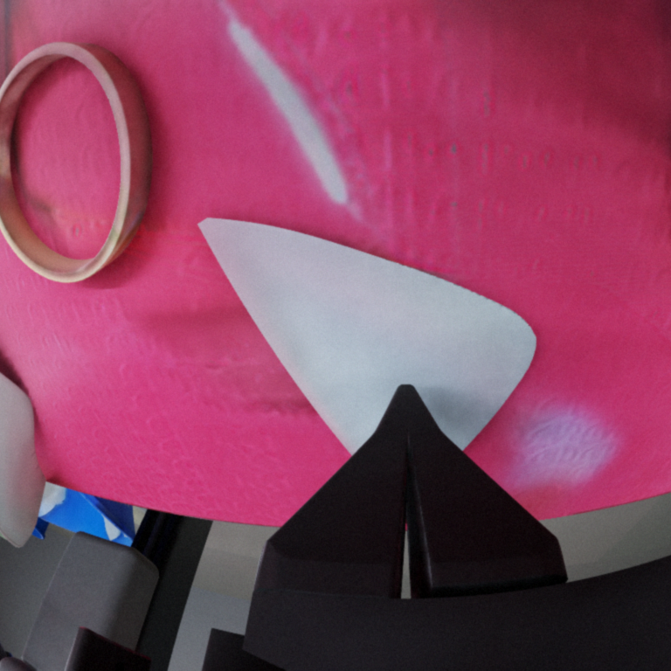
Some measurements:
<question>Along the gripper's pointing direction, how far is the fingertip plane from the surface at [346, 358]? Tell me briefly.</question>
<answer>About 0.011 m.</answer>
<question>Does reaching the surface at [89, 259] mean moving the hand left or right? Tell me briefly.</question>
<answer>That's left.</answer>
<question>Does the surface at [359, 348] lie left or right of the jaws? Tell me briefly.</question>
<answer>Confirmed: left.</answer>
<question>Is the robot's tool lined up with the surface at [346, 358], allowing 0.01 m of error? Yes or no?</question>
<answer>no</answer>
